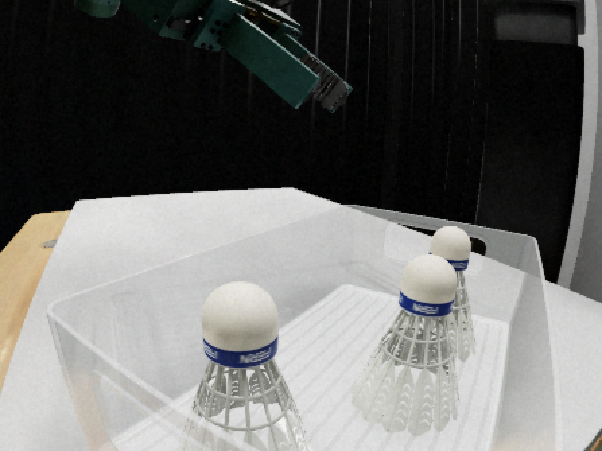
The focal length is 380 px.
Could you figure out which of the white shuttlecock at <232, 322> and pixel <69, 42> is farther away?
Pixel <69, 42>.
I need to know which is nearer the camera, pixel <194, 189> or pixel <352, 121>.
Pixel <194, 189>.
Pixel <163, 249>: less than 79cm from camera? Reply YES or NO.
YES.
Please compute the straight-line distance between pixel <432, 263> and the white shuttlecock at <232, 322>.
9.2cm.
